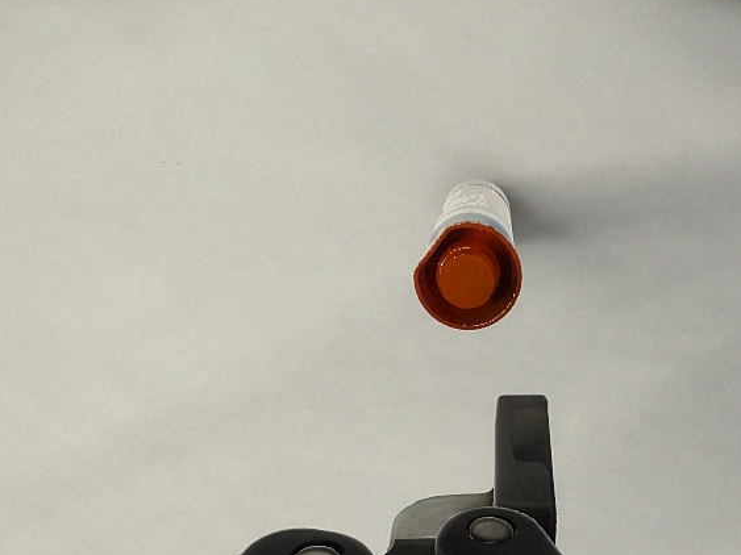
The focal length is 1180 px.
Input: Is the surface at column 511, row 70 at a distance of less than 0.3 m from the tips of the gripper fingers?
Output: Yes
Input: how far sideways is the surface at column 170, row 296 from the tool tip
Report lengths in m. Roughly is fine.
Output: Lining my fingers up with the surface at column 170, row 296 takes a sideways move of 0.12 m to the left.
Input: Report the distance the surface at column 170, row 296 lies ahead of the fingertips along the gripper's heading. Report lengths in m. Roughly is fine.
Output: The forward distance from the fingertips along the gripper's axis to the surface at column 170, row 296 is 0.15 m.
